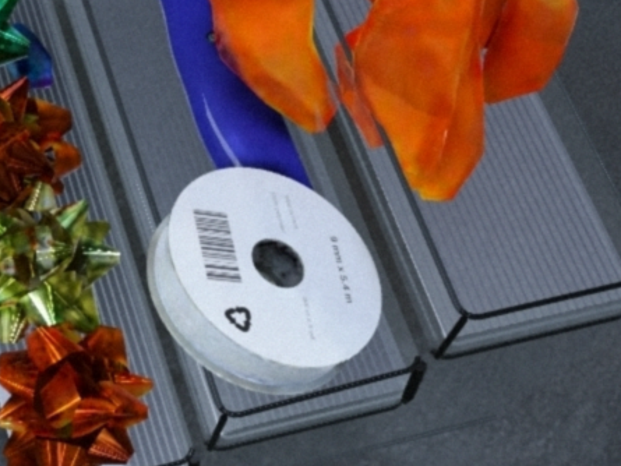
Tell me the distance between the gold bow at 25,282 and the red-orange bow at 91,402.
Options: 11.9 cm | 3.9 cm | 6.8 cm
6.8 cm
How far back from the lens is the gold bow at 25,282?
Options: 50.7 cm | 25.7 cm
50.7 cm
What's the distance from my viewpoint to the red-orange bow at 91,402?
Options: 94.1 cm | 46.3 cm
46.3 cm
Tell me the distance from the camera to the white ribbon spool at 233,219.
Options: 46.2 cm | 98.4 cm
46.2 cm
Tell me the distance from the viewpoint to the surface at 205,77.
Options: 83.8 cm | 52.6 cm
52.6 cm
